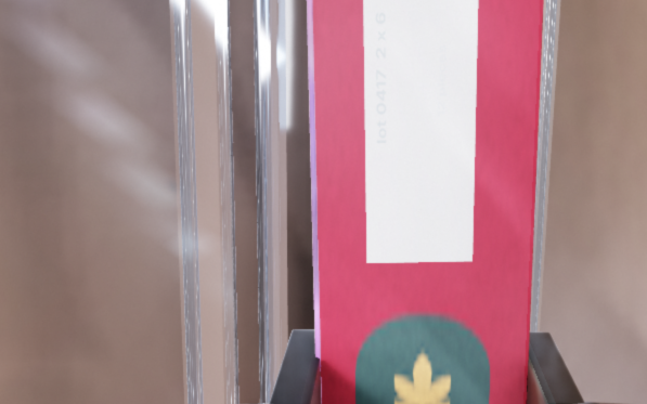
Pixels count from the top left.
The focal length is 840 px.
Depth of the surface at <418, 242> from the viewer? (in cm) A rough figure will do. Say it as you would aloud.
Fifteen centimetres
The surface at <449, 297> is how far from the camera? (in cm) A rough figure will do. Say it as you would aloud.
Fifteen centimetres
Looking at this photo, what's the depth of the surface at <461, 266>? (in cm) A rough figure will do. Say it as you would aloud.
Fifteen centimetres
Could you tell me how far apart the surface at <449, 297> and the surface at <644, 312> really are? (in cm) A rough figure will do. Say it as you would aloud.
Twelve centimetres
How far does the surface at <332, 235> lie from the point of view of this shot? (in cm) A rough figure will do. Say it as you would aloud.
Fifteen centimetres
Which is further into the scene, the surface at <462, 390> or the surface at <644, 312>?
The surface at <644, 312>
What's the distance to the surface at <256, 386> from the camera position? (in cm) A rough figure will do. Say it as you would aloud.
Twenty-six centimetres
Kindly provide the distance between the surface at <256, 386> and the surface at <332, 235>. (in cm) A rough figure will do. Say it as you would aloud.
Thirteen centimetres
